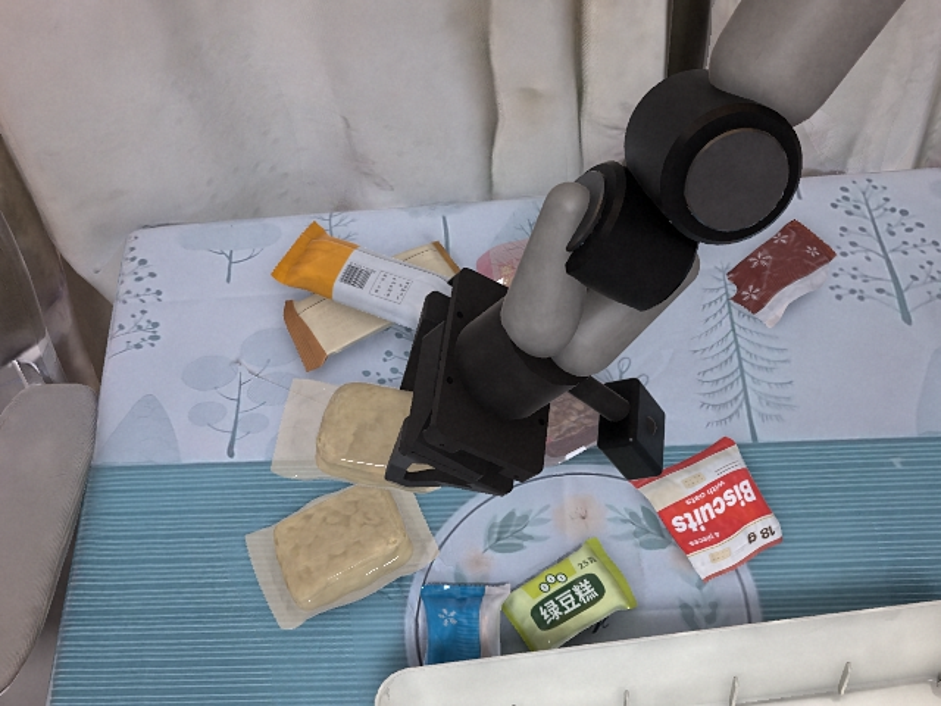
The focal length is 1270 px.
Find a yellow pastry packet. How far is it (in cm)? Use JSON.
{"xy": [322, 427], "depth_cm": 71.4}
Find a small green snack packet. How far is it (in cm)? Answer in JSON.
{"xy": [541, 609], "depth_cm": 74.2}
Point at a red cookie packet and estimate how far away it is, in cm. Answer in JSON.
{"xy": [699, 521], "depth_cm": 78.1}
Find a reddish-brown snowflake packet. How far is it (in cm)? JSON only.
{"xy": [762, 284], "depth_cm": 88.6}
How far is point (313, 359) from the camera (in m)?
0.875
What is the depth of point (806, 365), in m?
0.852
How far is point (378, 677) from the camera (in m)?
0.743
